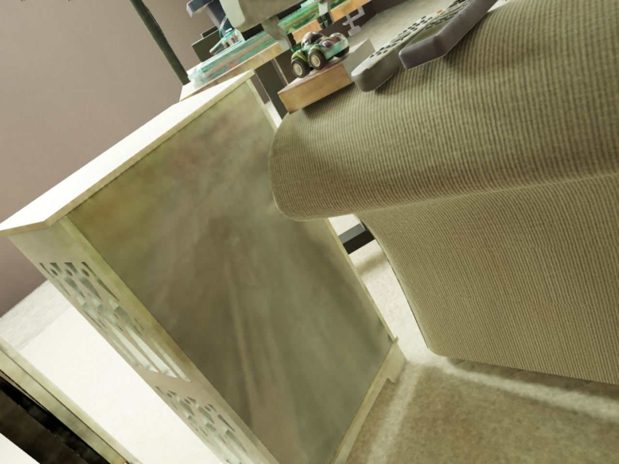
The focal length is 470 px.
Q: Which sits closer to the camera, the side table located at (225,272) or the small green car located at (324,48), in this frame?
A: small green car
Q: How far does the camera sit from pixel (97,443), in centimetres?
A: 119.9
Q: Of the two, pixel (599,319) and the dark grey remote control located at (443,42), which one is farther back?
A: pixel (599,319)
